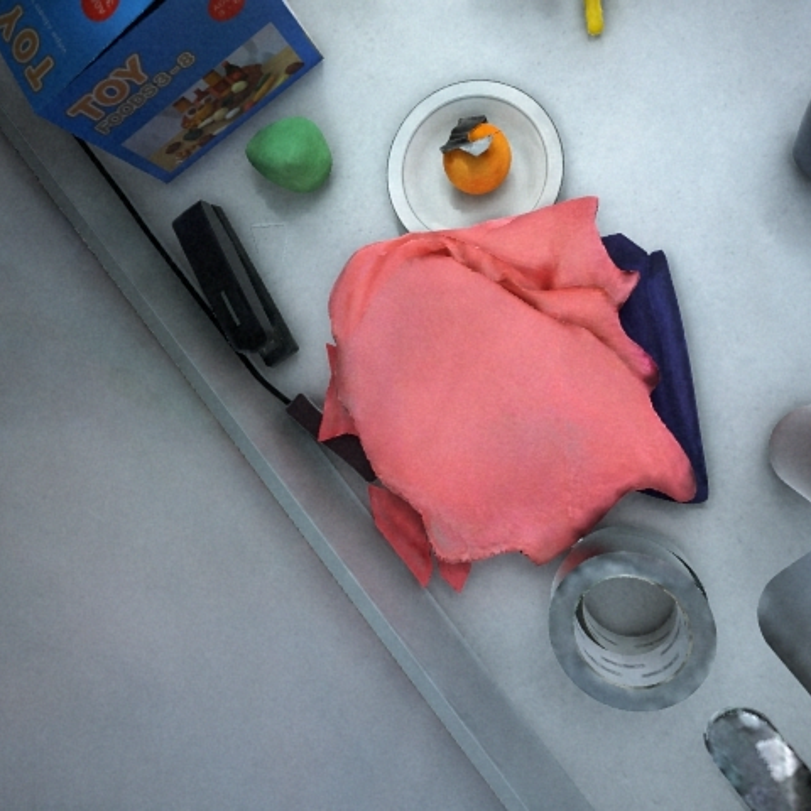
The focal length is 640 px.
Operator: Edge to edge, how wide is the orange fruit at pixel 477,157, in cm? Answer in JSON.
Robot: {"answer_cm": 6.0}
Operator: Depth to the tumbler at pixel 796,438, please. Measure in cm. Answer in JSON.
Robot: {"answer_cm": 44.6}
